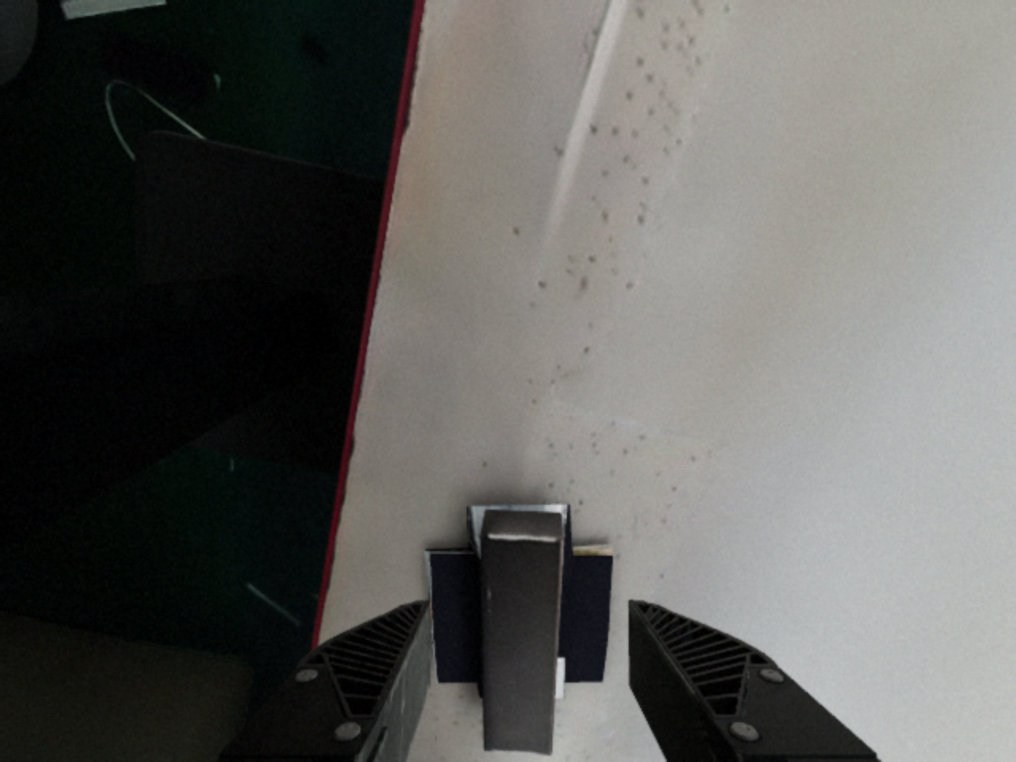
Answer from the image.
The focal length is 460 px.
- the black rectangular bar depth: 10.3 inches
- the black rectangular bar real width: 1.6 inches
